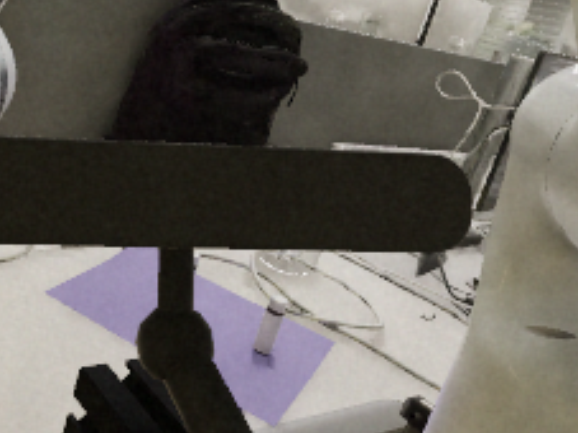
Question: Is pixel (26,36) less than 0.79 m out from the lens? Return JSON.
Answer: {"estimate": false}

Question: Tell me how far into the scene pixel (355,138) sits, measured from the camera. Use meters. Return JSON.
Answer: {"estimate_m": 1.92}

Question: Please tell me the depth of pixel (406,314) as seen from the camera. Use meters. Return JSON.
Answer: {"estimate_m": 1.20}

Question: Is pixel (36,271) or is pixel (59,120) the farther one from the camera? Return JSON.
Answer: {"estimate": "pixel (59,120)"}

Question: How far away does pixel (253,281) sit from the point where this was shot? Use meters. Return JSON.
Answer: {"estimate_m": 1.10}

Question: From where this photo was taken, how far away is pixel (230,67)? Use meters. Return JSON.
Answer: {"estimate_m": 1.23}

